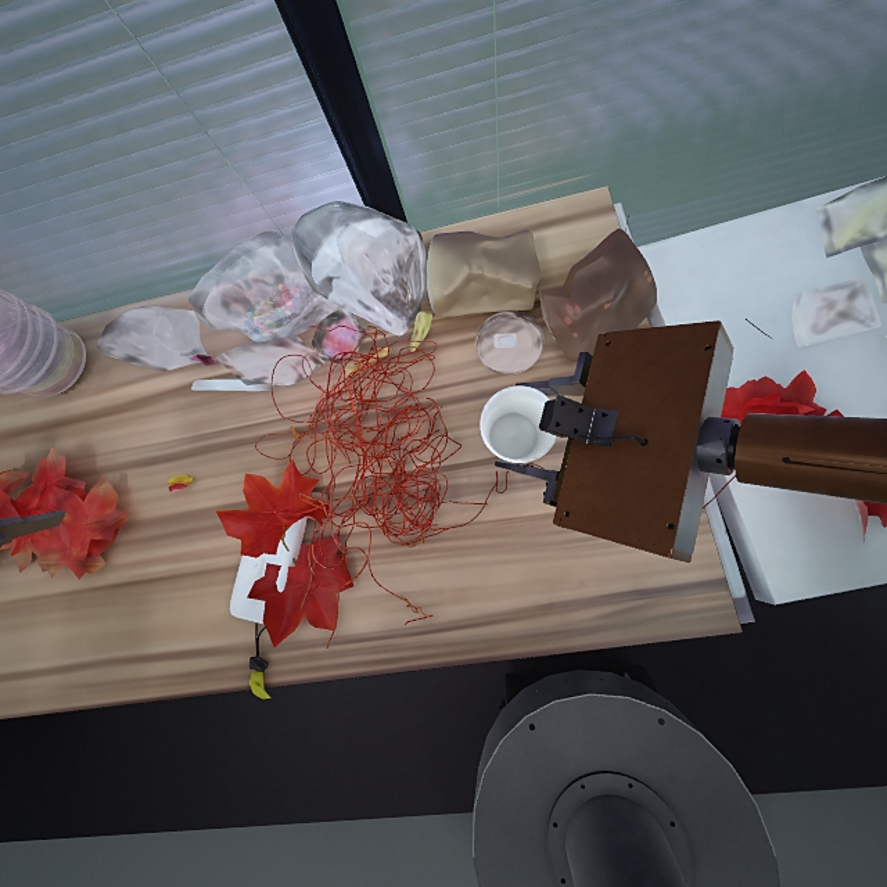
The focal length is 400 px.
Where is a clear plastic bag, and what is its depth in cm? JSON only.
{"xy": [331, 258], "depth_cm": 48.0}
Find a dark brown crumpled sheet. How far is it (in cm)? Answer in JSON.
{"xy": [600, 294], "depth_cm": 46.6}
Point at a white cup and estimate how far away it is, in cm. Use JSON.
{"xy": [506, 427], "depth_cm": 44.0}
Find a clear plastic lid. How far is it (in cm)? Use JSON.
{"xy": [521, 333], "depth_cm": 54.1}
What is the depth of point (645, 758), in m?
0.76
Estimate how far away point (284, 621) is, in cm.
48.8
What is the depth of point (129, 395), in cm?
61.9
